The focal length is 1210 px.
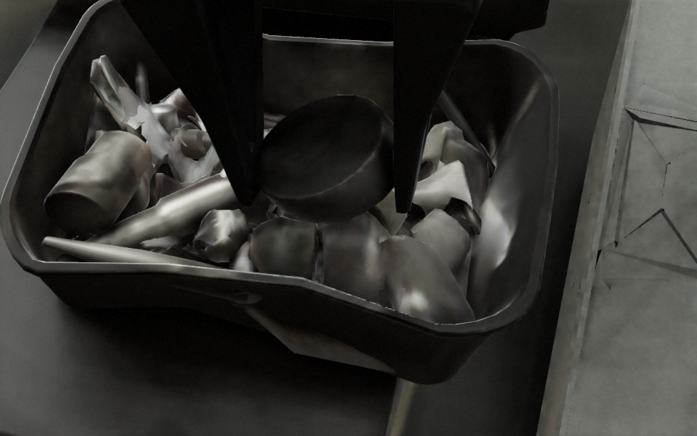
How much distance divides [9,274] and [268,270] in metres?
0.099

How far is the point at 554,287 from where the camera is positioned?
3.353 feet

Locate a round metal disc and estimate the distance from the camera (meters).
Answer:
[336,137], 0.333 meters

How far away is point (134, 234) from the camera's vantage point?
0.368 meters

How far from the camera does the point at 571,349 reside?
70.7cm

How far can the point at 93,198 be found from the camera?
14.27 inches

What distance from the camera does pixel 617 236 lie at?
0.757 meters

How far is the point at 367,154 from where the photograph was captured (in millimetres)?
324

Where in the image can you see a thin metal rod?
[444, 95]

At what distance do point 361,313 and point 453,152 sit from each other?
7.7 centimetres

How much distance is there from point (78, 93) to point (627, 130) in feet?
1.636

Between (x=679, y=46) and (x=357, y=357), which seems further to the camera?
(x=679, y=46)

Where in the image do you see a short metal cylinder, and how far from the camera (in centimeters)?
[103, 178], 37.0 centimeters

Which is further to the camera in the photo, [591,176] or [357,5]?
[591,176]

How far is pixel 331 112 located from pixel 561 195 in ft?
2.512

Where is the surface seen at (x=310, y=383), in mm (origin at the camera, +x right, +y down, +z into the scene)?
(-12, 52, 381)

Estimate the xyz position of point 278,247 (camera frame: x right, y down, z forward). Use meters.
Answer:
(-0.021, 0.009, 0.365)

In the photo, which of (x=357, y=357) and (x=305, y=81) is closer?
(x=357, y=357)

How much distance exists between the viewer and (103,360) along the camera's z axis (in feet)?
1.264

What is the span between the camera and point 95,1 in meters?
0.485
